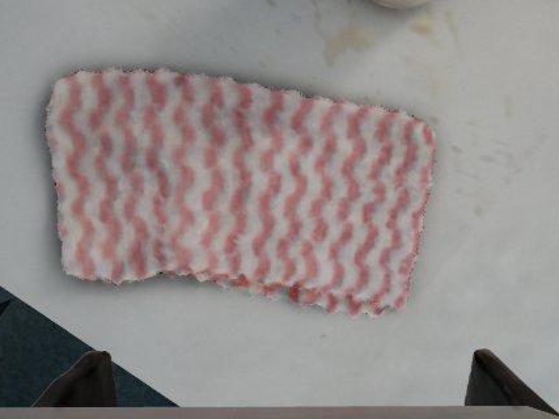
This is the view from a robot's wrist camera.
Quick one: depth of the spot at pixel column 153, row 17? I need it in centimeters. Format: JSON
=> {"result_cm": 28.6}
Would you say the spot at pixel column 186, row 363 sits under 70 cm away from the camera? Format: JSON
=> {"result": true}
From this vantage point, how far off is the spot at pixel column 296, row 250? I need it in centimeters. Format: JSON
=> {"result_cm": 28.1}
